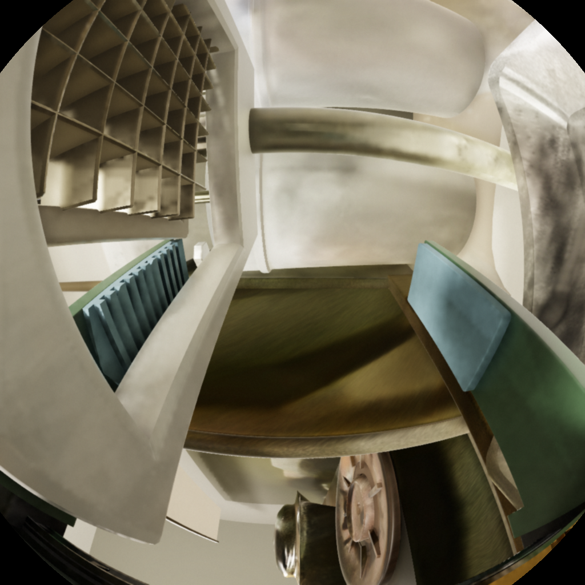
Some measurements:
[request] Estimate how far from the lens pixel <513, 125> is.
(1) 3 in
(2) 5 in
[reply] (1) 3 in
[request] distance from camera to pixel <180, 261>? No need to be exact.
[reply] 3 in.
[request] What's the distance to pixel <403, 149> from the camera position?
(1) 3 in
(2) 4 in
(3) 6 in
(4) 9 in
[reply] (2) 4 in
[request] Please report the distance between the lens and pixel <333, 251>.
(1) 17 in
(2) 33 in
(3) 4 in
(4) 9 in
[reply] (4) 9 in
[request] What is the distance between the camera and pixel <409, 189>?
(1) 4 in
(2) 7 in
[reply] (2) 7 in
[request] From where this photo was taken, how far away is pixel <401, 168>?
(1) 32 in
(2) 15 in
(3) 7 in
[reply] (3) 7 in
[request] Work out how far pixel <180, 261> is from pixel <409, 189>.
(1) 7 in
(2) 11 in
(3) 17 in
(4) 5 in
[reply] (1) 7 in
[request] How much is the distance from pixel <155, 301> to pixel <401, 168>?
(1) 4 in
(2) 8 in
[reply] (2) 8 in
